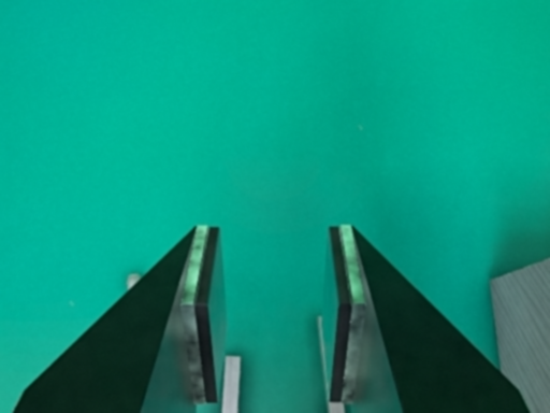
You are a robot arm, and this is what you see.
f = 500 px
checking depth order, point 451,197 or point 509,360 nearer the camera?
point 509,360
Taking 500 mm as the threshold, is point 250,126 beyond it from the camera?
nope
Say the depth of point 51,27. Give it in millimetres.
341 mm
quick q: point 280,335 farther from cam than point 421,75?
nope
